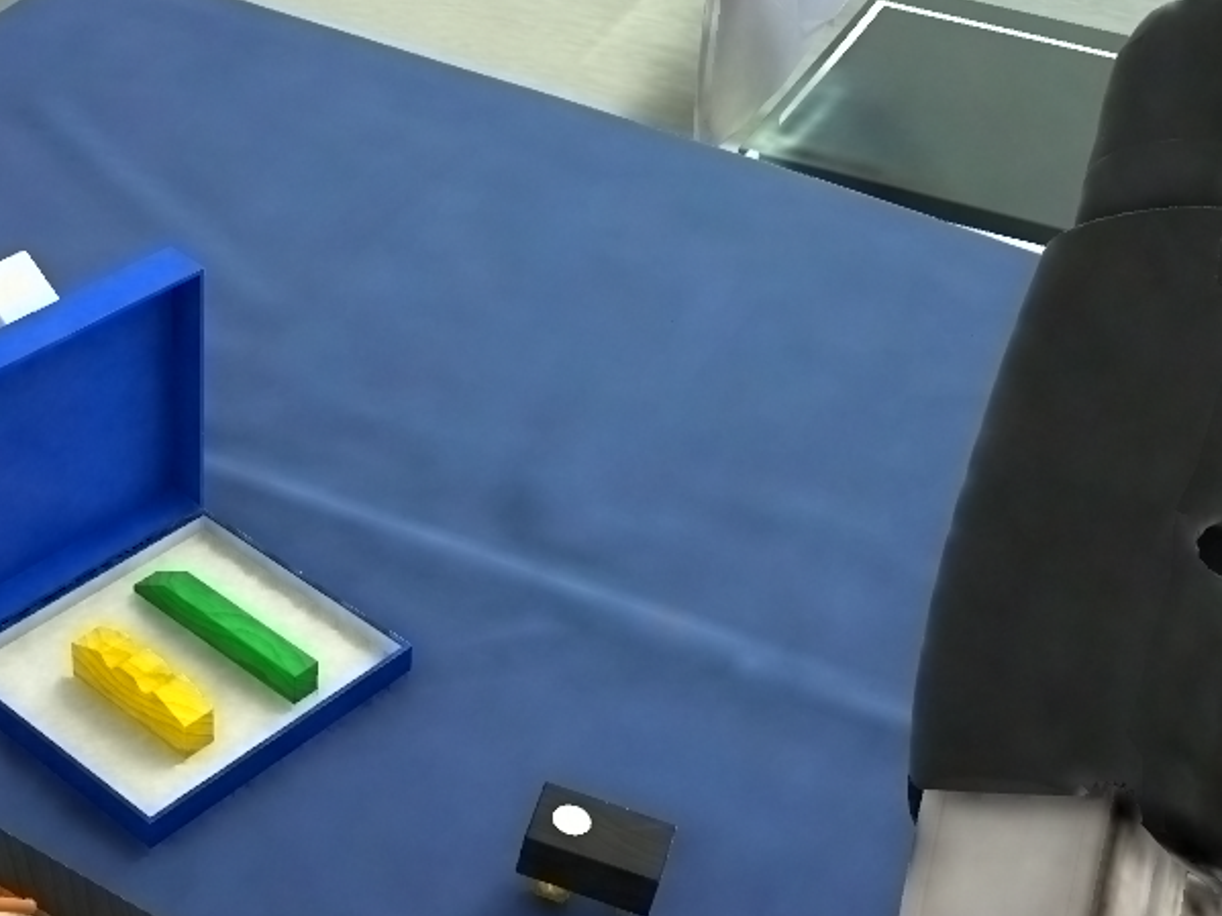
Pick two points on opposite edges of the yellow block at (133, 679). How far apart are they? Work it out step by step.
Actual size ≈ 5.5 cm
Edge pixels: (79, 638), (213, 739)
Size in pixels = √((213 - 79)² + (739 - 638)²) = 168 px
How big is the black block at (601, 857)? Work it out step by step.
Actual size ≈ 3.9 cm
Edge pixels: (526, 833), (660, 877)
Size in pixels = √((660 - 526)² + (877 - 833)²) = 141 px
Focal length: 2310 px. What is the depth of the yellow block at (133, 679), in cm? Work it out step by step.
Distance from the camera = focal length × actual size / size in pixels = 2310 × 5.5 / 168 = 75.6 cm
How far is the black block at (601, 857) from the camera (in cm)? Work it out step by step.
Distance from the camera = focal length × actual size / size in pixels = 2310 × 3.9 / 141 = 63.9 cm
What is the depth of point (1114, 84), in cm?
49.3
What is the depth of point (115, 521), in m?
0.788
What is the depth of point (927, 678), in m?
0.462
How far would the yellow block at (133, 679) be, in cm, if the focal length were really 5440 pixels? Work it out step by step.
Distance from the camera = focal length × actual size / size in pixels = 5440 × 5.5 / 168 = 178.1 cm
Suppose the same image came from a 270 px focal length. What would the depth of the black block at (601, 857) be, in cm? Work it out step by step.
Distance from the camera = focal length × actual size / size in pixels = 270 × 3.9 / 141 = 7.5 cm
